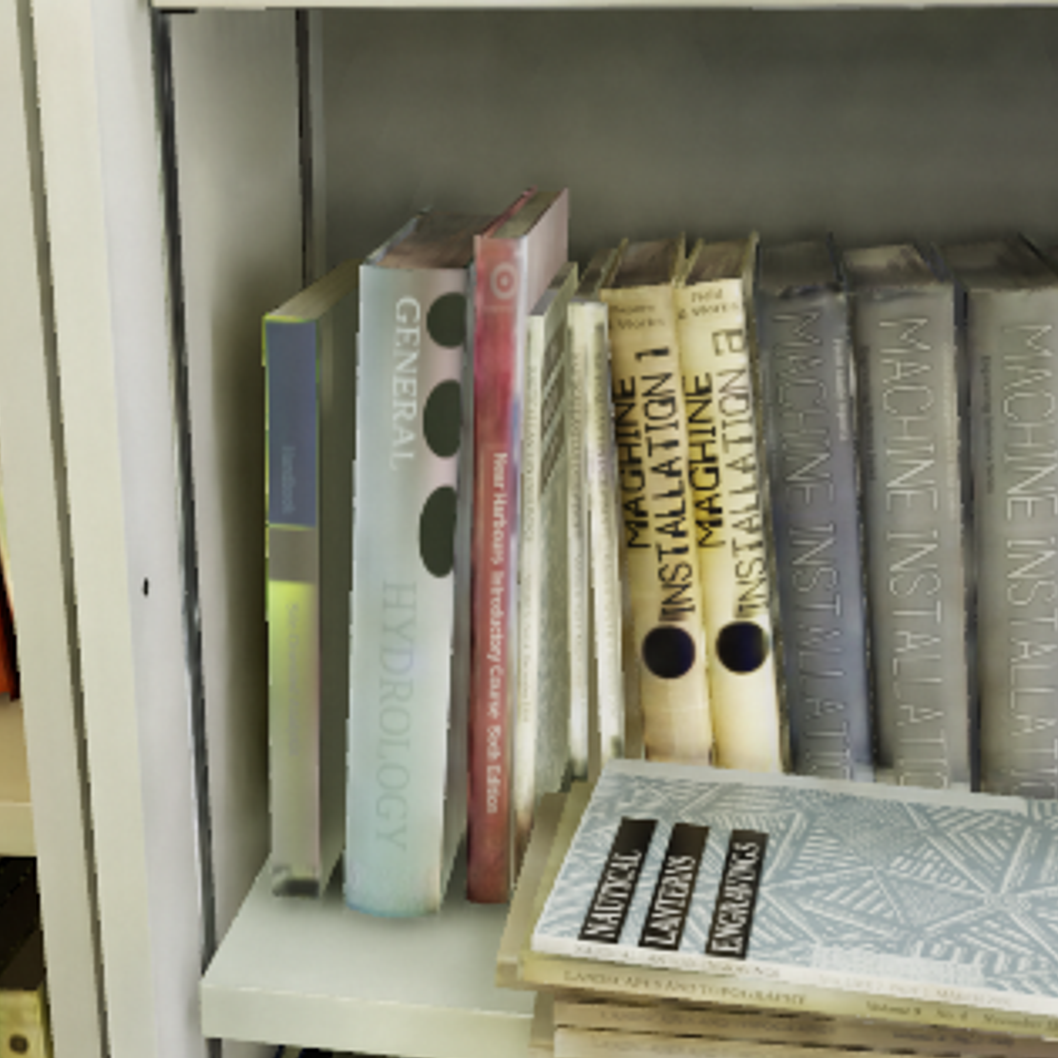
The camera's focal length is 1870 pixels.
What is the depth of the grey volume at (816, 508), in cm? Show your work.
True span ~ 3.6 cm
Endpoints: (769, 512), (859, 506)
Span in pixels = sqrt((859 - 769)**2 + (512 - 506)**2) = 90 px
Depth = focal length * true span / span in pixels = 1870 * 3.6 / 90 = 74.8 cm
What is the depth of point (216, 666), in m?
0.758
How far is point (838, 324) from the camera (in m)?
0.735
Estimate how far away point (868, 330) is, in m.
0.734
